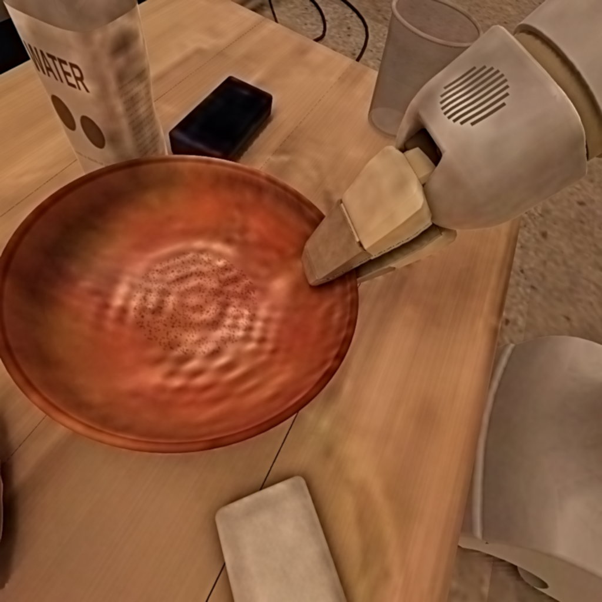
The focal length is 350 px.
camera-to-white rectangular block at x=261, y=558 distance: 22 cm.
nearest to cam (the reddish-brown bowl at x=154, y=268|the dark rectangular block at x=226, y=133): The reddish-brown bowl.
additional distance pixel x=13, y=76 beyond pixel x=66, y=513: 17 cm.
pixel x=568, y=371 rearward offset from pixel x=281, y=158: 15 cm.
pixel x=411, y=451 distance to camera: 28 cm.
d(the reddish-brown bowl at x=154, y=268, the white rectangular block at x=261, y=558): 21 cm.
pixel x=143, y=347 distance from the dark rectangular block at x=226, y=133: 26 cm.
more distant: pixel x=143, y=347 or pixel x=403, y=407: Pixel x=403, y=407.
